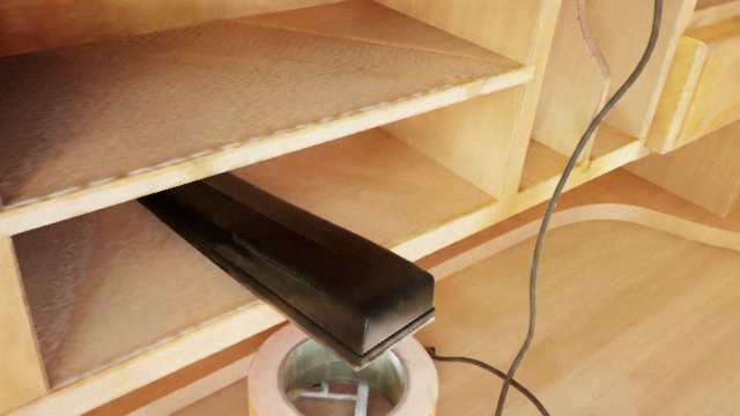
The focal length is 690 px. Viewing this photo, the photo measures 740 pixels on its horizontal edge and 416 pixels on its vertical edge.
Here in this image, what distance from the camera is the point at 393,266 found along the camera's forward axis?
298mm

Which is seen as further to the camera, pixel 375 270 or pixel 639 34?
pixel 639 34

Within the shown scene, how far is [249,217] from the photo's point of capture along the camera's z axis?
33.6 centimetres

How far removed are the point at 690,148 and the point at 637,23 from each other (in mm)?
268

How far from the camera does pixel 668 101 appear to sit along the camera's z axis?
46.6cm

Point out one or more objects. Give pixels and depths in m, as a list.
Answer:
- black keyboard cable (584, 140): 0.339 m
- wooden drawer (690, 86): 0.454 m

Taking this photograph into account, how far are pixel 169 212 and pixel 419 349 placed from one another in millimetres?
186

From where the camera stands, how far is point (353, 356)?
0.910 ft

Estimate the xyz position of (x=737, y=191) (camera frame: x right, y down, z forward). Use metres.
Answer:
(0.353, -0.016, 0.660)

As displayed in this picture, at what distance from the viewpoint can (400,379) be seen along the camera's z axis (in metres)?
0.440

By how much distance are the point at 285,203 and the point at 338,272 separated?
70mm

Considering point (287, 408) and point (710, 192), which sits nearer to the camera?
point (287, 408)

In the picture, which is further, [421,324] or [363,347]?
[421,324]

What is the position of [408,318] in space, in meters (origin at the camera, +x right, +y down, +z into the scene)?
(0.016, 0.047, 0.292)

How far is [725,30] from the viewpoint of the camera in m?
0.459

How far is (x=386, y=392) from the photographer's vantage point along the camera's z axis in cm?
46.5

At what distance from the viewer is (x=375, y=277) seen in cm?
29.0

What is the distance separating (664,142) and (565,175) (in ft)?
0.558
